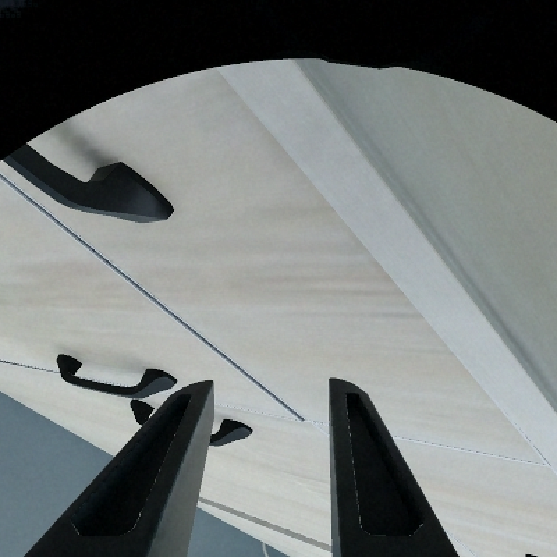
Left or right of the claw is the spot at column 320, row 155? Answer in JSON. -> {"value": "right"}
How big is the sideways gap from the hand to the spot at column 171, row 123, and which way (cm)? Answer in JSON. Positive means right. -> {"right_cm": -3}
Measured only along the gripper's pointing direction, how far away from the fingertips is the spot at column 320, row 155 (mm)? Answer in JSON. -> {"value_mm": 17}
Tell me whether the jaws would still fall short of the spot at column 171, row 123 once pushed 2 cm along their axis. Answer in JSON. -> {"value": true}
